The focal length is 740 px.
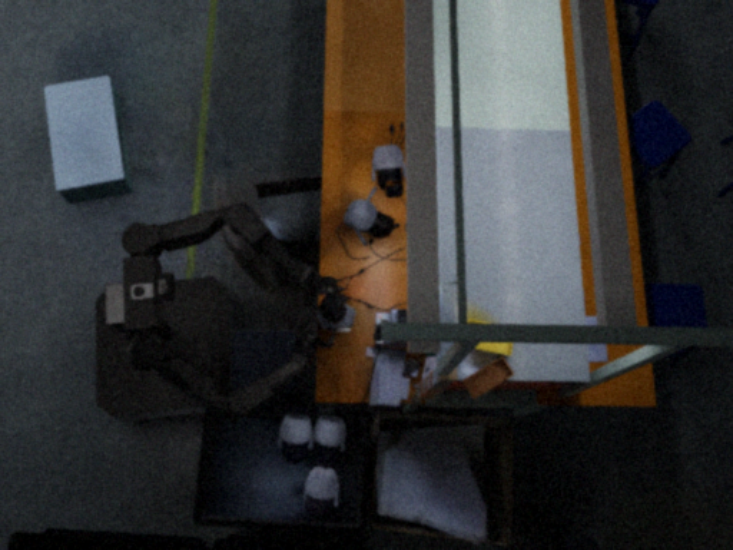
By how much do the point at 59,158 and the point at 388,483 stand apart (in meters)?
2.280

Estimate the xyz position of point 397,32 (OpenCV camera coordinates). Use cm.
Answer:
(13.9, -109.6, 333.2)

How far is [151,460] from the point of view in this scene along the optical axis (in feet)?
11.392

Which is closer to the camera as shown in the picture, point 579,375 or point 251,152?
point 579,375

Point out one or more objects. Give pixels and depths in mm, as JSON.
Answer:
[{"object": "brown box", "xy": [483, 381], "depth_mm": 2446}, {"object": "dark crate", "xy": [202, 477], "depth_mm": 2839}, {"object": "pale box", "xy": [93, 141], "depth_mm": 3731}]

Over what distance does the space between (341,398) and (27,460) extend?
1.647 m

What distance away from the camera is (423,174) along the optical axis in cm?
199.2

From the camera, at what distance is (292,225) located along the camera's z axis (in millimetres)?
3404

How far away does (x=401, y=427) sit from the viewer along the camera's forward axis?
11.504 feet

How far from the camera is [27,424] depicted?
3.494 meters

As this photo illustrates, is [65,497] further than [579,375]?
Yes

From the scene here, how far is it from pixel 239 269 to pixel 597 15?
219.9 centimetres

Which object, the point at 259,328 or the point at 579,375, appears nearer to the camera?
the point at 579,375

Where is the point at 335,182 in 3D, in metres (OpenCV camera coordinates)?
(-0.130, -0.389, 3.108)

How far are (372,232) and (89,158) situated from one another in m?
1.647

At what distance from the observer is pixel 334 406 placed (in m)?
3.583

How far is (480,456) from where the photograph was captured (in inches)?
118.88

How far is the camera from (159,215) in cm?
382.3
